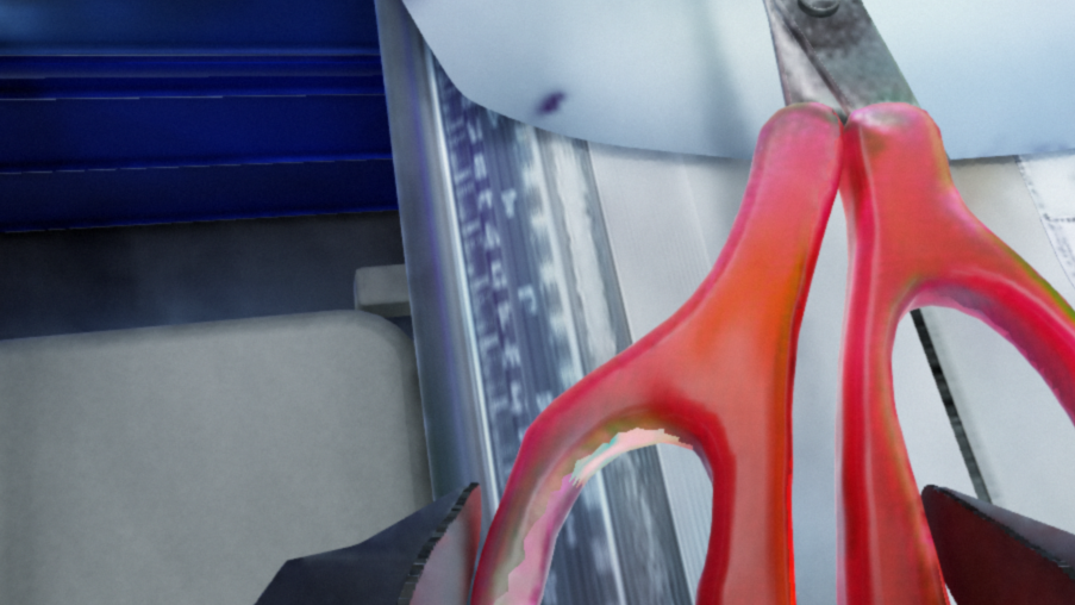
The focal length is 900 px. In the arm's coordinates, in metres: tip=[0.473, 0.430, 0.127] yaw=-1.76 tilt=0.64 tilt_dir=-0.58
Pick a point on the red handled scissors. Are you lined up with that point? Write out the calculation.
Red handled scissors: pixel (914, 254)
Going straight down, the gripper lands at: (559, 568)
Gap right in the picture ≈ 0.028 m
Gap up in the picture ≈ 0.033 m
Picture right, in the arm's axes = (cos(yaw), sin(yaw)) = (cos(-1.76), sin(-1.76)) = (-0.188, -0.982)
Picture up, in the arm's axes = (-sin(yaw), cos(yaw)) = (0.982, -0.188)
Move = gap right · picture right + gap up · picture up = 0.028 · (-0.188, -0.982) + 0.033 · (0.982, -0.188) = (0.027, -0.034) m
Goal = tip + move = (0.473, 0.430) + (0.027, -0.034) = (0.500, 0.396) m
Distance to move = √(0.027² + (-0.034)²) = 0.043 m
Lined up (within 0.02 m)? 0.043 ≥ 0.02, so no
